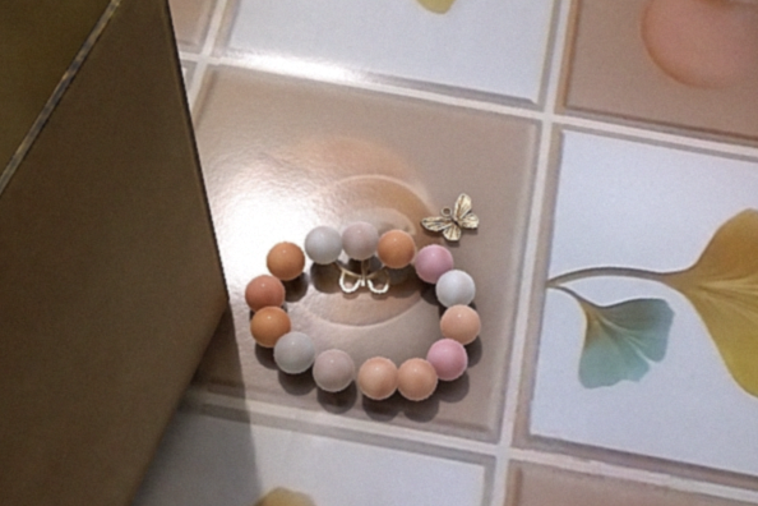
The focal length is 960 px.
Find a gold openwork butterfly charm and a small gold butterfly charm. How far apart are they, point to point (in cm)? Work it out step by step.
Gold openwork butterfly charm: at (365, 277), depth ≈ 24.9 cm
Small gold butterfly charm: at (453, 237), depth ≈ 25.8 cm
Difference in the image plane ≈ 2.5 cm
Depth difference = 25.8 - 24.9 = 0.9 cm
Straight-line distance = sqrt(difference in the image plane^2 + depth difference^2) = sqrt(2.5^2 + 0.9^2) = 2.7 cm
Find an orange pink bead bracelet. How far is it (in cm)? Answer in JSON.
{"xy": [433, 267], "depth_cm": 24.4}
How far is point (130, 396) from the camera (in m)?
0.19
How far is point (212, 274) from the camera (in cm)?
22.4
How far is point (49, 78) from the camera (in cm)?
18.0
